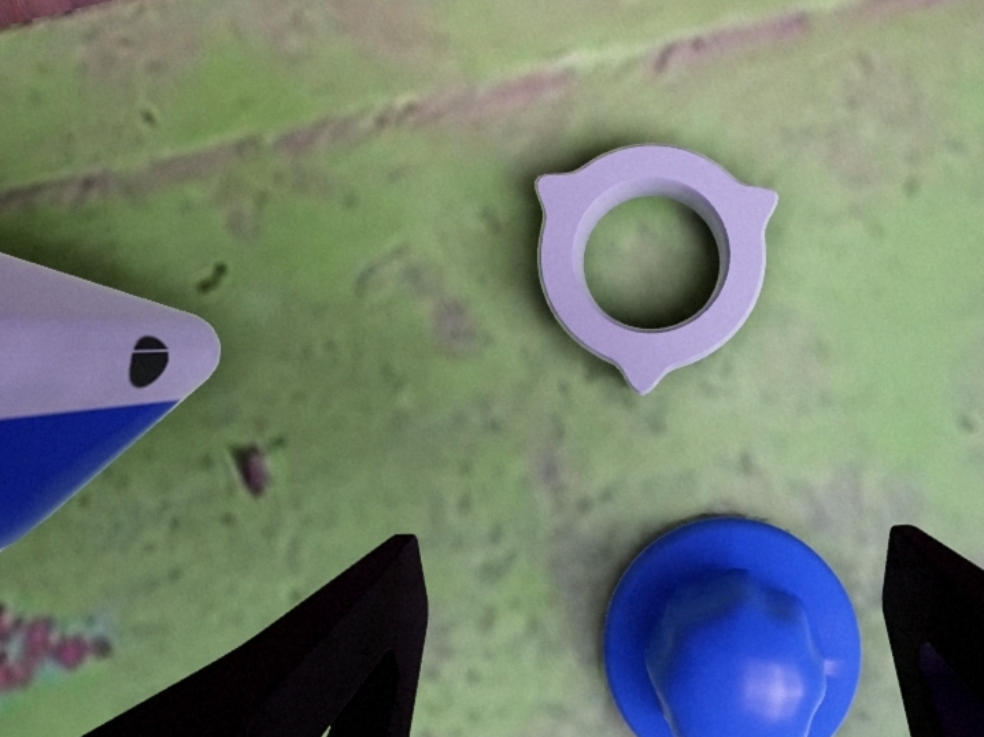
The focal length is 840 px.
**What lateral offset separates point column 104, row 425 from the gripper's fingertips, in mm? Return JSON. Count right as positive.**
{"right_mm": -95}

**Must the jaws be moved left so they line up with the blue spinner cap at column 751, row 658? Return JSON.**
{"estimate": false}

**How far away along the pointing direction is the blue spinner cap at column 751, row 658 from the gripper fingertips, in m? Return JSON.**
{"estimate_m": 0.029}

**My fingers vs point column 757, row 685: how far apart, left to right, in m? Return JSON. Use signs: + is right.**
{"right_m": 0.021}

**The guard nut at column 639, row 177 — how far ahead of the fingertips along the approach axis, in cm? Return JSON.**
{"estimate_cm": 8.4}

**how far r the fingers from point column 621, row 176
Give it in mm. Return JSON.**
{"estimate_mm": 90}

